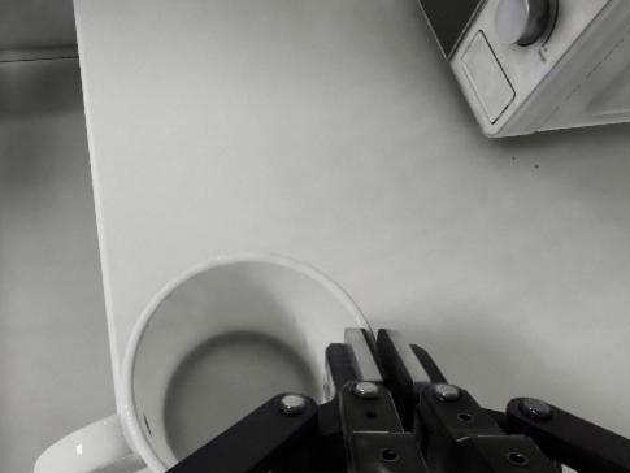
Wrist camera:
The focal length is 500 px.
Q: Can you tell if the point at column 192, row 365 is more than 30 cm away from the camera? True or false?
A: False
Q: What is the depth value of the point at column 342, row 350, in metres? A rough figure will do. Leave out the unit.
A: 0.15
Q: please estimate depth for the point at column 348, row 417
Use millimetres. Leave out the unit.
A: 108
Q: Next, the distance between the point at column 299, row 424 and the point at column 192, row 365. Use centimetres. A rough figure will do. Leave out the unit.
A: 14
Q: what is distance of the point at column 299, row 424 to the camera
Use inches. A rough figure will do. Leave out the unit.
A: 4
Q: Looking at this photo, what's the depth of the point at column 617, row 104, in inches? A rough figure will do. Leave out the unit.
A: 14
